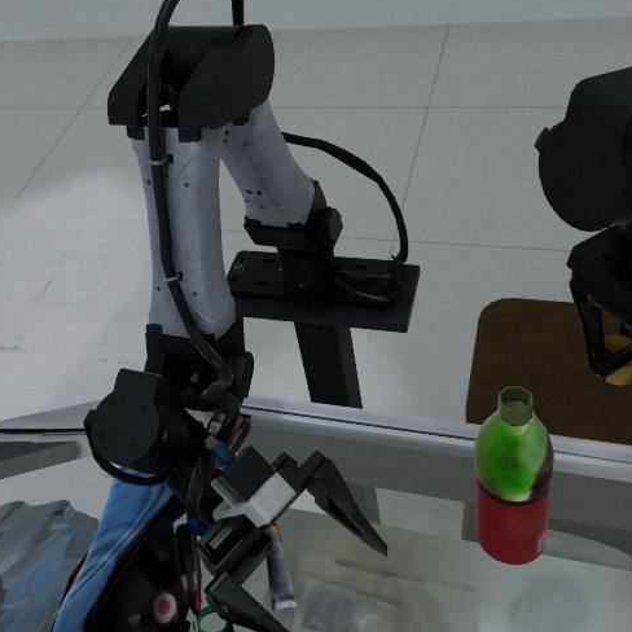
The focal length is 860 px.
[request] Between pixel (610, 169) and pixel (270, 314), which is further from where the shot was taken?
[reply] pixel (270, 314)
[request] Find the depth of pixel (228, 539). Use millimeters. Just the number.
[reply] 667
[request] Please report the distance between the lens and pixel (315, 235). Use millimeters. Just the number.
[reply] 914
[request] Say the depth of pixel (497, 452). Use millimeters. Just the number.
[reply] 671
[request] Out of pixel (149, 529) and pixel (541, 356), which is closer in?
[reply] pixel (149, 529)
